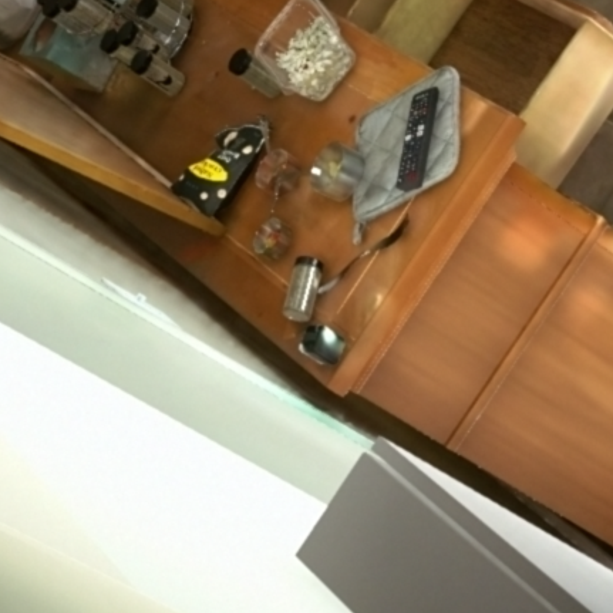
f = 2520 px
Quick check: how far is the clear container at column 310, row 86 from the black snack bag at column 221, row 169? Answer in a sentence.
A straight line from the clear container at column 310, row 86 to the black snack bag at column 221, row 169 would be 0.21 m long.
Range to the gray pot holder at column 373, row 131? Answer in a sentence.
From where the picture was taken, the gray pot holder at column 373, row 131 is about 3.84 m away.
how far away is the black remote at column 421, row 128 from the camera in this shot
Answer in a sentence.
The black remote at column 421, row 128 is at a depth of 3.72 m.
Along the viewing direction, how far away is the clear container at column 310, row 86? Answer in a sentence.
Relative to the camera, the clear container at column 310, row 86 sits at a depth of 3.97 m.
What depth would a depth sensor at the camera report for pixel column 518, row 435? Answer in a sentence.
From where the picture was taken, pixel column 518, row 435 is about 3.91 m away.
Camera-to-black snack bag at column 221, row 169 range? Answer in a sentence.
The black snack bag at column 221, row 169 sits 4.06 m from the camera.
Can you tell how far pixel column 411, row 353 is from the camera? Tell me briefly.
The depth of pixel column 411, row 353 is 3.76 m.
